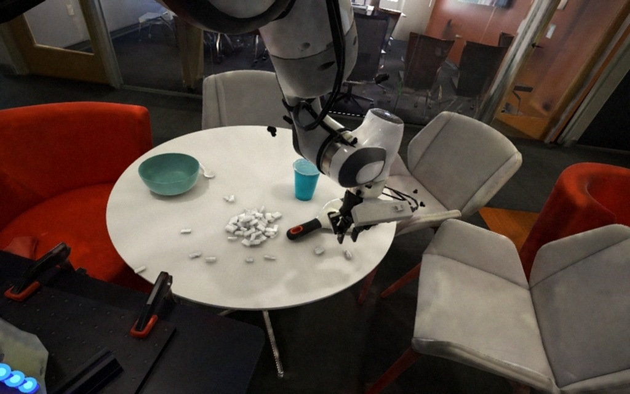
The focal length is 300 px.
What's the z-distance of the green bowl at <168, 167> from the camera? [meters]

0.986m

How far is the teal cup at <306, 168> from me, looking through this camera? [meters]

0.985m

I need to know which of point <47, 136> and point <557, 335> is farther from the camera.

Point <47, 136>

Depth to point <120, 283>, please. [meters]

1.095m

Camera-to-point <123, 227> range? [meters]

0.793m

The green bowl at <168, 167> from the teal cup at <306, 168>, distance? [meters]

0.458m

what is the distance from camera to point <139, 286> minus the distance to point <604, 382>
[meters]

0.450m

what is distance of point <553, 277> to the camera
[meters]

1.120m

